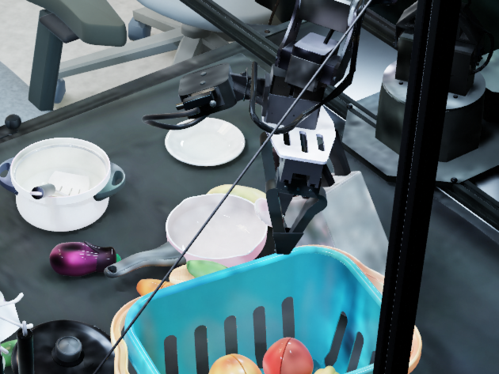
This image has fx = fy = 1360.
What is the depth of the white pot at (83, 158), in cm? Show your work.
Real size ~ 12.2 cm
Edges: (19, 211), (105, 153)
Apparent size = sqrt((105 - 19)**2 + (211 - 153)**2) = 104 px
Depth = focal length * real size / apparent size = 1360 * 12.2 / 104 = 159.5 cm
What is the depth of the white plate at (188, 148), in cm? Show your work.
Real size ~ 9.9 cm
Edges: (164, 141), (244, 141)
Apparent size = 244 - 164 = 80 px
Depth = focal length * real size / apparent size = 1360 * 9.9 / 80 = 168.3 cm
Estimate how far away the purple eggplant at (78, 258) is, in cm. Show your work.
Real size ~ 7.7 cm
Edges: (49, 260), (119, 256)
Apparent size = sqrt((119 - 49)**2 + (260 - 256)**2) = 70 px
Depth = focal length * real size / apparent size = 1360 * 7.7 / 70 = 149.6 cm
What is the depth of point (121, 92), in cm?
178.7
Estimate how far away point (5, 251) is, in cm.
153.9
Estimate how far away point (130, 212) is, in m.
1.594
